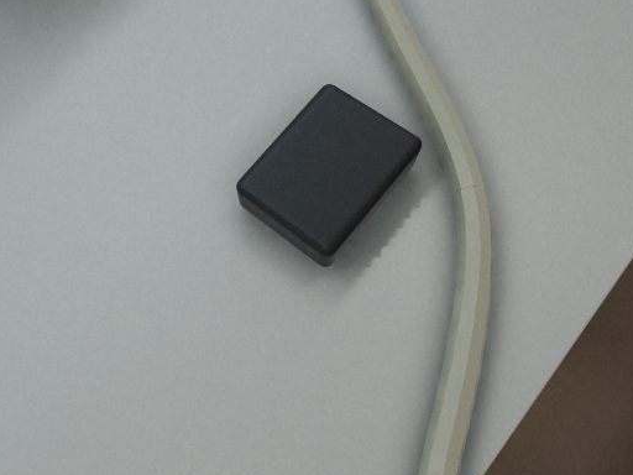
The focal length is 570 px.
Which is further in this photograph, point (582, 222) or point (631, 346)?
point (631, 346)

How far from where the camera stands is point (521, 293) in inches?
7.24

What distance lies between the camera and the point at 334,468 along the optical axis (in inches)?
6.49

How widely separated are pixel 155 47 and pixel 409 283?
0.126 m

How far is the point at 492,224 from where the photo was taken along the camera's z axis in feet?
0.625

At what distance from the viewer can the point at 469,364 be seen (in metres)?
0.165

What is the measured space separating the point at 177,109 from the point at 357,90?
0.064m

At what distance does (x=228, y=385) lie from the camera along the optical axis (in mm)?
170

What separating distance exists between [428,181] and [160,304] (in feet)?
0.313

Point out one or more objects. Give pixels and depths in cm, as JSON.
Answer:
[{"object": "black adapter", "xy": [327, 175], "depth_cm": 17.4}]

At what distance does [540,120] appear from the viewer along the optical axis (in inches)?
7.99

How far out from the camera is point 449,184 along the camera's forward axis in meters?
0.194

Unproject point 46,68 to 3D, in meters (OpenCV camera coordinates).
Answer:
(-0.104, -0.066, 0.202)

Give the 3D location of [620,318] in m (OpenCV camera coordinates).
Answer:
(0.437, 0.117, 0.958)

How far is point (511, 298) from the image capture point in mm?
183

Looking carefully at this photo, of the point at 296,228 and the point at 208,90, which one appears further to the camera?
the point at 208,90

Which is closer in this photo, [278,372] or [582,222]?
[278,372]

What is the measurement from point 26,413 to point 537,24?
0.707ft
